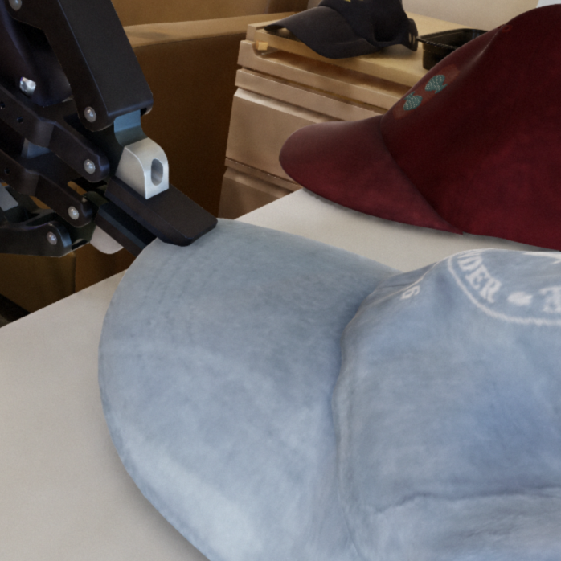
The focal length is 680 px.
Relative to the spot at (27, 60), the spot at (548, 30) is further back by 7.5 in.
The 3D distance between the spot at (556, 88) and the dark cap at (349, 7) comes to 28.1 in.
The dark cap at (349, 7) sits 42.0 in from the camera.
From where the picture was taken, the spot at (440, 125) is about 17.3 in away.
